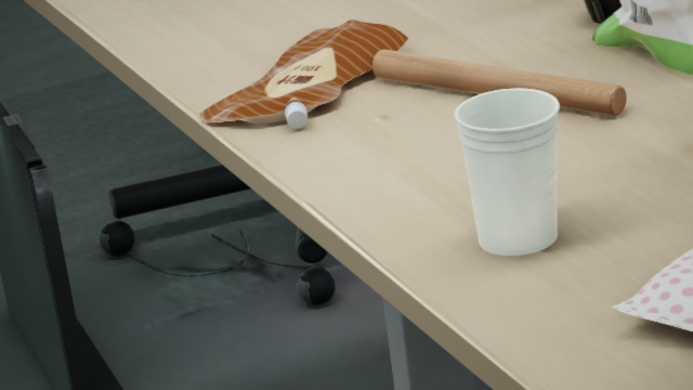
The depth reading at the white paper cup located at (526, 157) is 1.60 metres.
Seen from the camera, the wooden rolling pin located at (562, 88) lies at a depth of 1.86 metres.
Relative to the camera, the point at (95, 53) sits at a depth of 2.19 metres.
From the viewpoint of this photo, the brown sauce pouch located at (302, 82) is 1.96 metres away.
